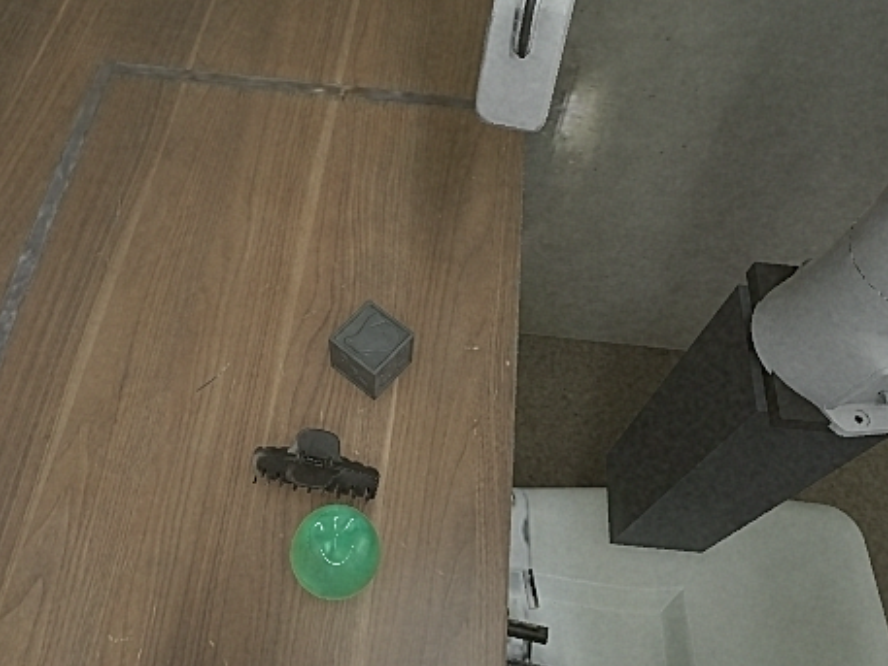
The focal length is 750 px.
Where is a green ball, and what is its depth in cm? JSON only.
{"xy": [329, 544], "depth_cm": 54.2}
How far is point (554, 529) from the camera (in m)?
1.137
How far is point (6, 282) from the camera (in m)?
0.718
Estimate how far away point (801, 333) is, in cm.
65.9
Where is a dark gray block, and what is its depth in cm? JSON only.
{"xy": [379, 358], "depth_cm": 64.2}
